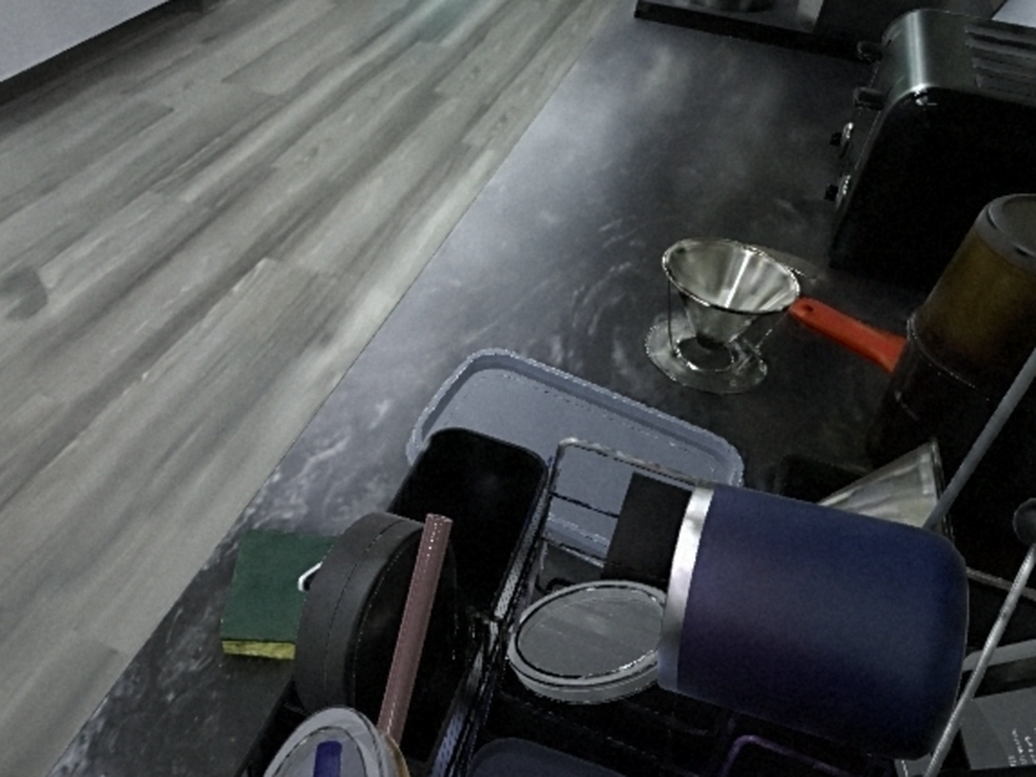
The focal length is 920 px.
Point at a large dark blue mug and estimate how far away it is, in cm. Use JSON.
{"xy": [828, 613], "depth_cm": 33.2}
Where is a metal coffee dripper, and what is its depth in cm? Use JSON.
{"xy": [732, 287], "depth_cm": 76.9}
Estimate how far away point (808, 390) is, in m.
0.75
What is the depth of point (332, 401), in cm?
70.3
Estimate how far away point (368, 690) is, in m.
0.34
